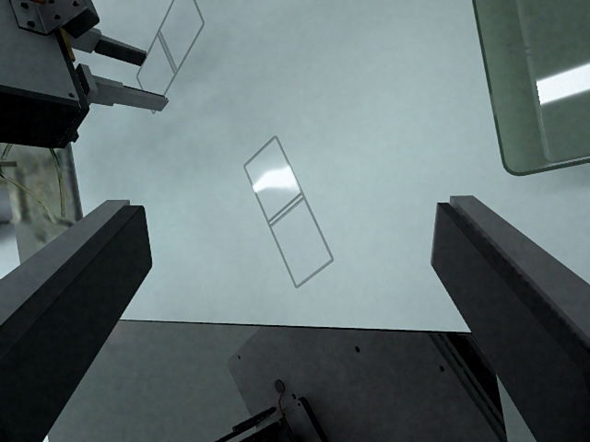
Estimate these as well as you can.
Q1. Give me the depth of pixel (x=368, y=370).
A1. Its depth is about 783 mm.

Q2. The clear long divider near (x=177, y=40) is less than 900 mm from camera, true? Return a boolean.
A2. true

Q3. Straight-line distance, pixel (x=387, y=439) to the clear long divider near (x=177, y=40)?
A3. 695 mm or so.

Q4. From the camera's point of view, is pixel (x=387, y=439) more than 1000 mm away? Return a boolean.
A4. false

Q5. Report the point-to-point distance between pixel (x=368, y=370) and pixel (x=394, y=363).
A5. 59 mm or so.

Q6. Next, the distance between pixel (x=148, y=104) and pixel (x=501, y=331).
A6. About 385 mm.

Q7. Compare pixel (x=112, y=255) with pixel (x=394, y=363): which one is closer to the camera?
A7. Looks like pixel (x=112, y=255).

